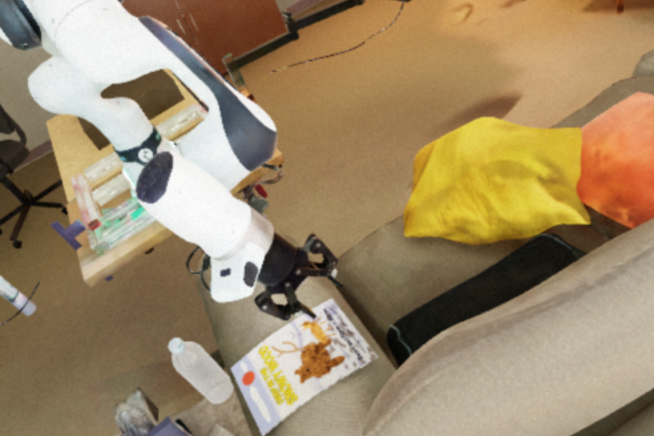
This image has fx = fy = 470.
[request] How much length does the book have, in centimeters? Answer in a sentence.
[reply] A ruler laid along the book would read about 22.5 centimetres.
[request] Which of the translucent bottle located at (197, 363) and the yellow pillow located at (507, 180) is at the greater distance from the camera? Answer in a sentence.
[reply] Of the translucent bottle located at (197, 363) and the yellow pillow located at (507, 180), the more distant from the viewpoint is the yellow pillow.
[request] What's the camera depth reading for the book, in centimeters? Answer in a sentence.
[reply] The distance from the camera to the book is 82.3 centimetres.
[request] I want to know how far the yellow pillow located at (507, 180) is from the book located at (261, 378). Use centimeters. Answer in a sentence.
[reply] A string stretched from the yellow pillow located at (507, 180) to the book located at (261, 378) would measure 71.5 centimetres.
